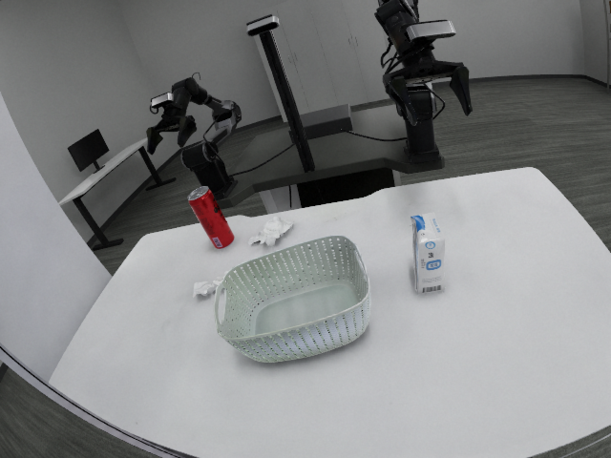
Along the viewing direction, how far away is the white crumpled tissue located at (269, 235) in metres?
0.623 metres

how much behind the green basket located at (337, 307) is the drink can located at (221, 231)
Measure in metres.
0.204 metres

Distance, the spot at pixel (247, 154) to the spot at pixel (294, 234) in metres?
0.652 metres

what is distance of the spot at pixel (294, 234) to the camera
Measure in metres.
0.638 metres

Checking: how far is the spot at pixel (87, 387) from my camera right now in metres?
0.418 metres

